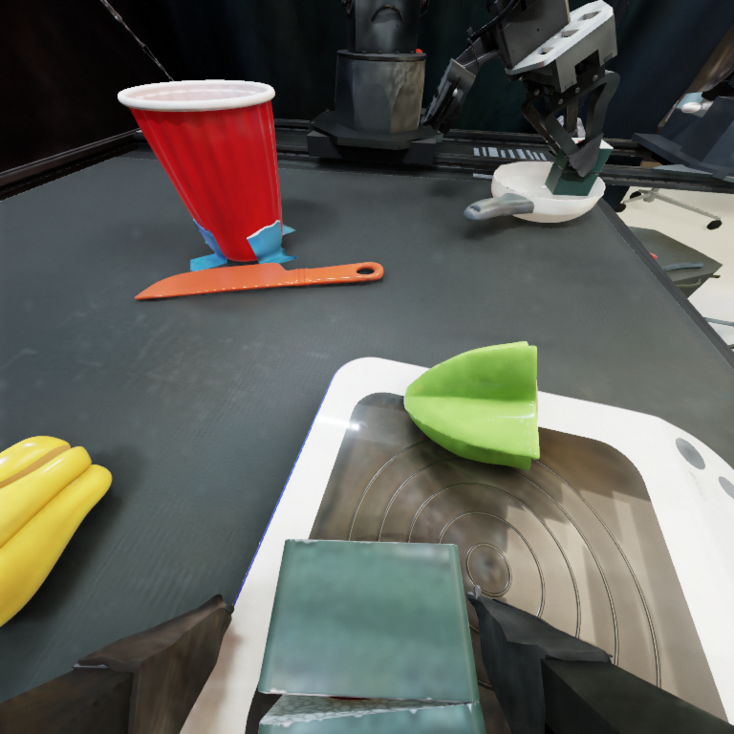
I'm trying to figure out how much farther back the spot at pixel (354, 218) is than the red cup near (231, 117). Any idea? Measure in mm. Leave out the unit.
147
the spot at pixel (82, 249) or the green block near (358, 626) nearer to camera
green block near (358, 626)
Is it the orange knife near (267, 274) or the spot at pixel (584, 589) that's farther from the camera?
orange knife near (267, 274)
